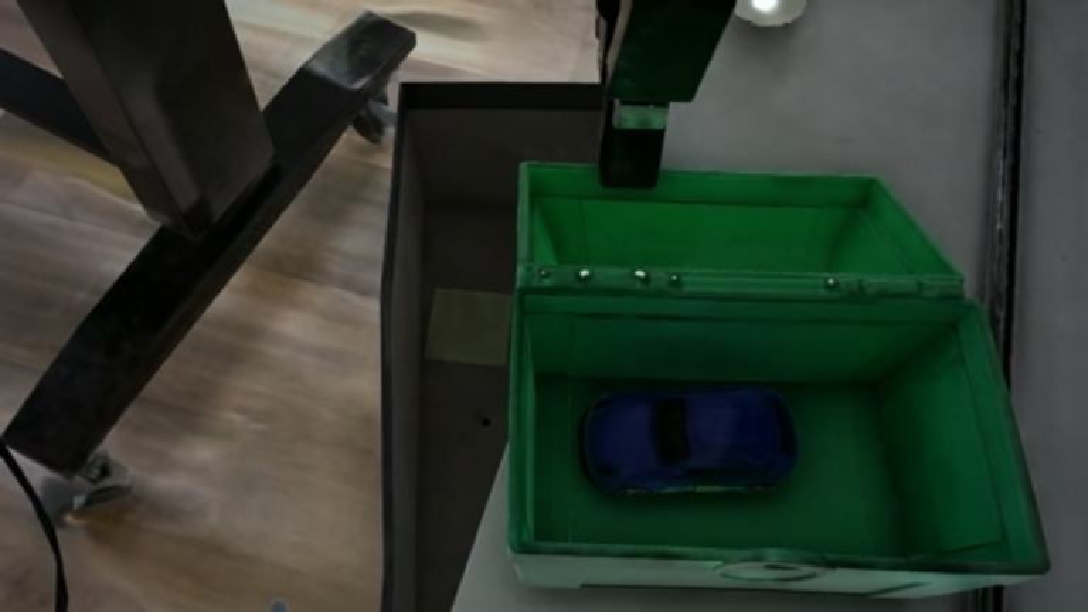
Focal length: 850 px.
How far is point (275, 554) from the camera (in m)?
0.85
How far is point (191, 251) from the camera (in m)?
0.82
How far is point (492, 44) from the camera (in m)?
1.17
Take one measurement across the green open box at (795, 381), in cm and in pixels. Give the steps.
Actual span ≈ 14.2 cm
Edges: (510, 373), (1007, 388)
Apparent span = sqrt((1007 - 510)^2 + (388 - 373)^2) = 497 px
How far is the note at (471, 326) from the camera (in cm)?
52.7
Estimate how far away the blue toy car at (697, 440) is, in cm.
27.2
